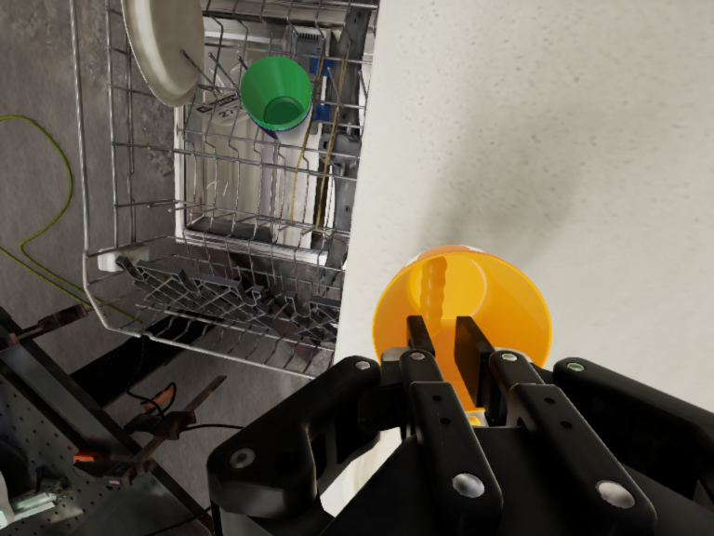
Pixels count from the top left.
Prompt: Does the point at <310, 523> or the dishwasher rack at <340, 136> sit farther from the camera? Tell me briefly.
Response: the dishwasher rack at <340, 136>

Prompt: For my depth test, please say which of the point at <33, 296> and the point at <598, 532> is the farther object. Tell me briefly.
Response: the point at <33, 296>

Prompt: depth from camera for the point at <569, 202>
Tell me briefly.
Response: Somewhere near 0.219 meters.

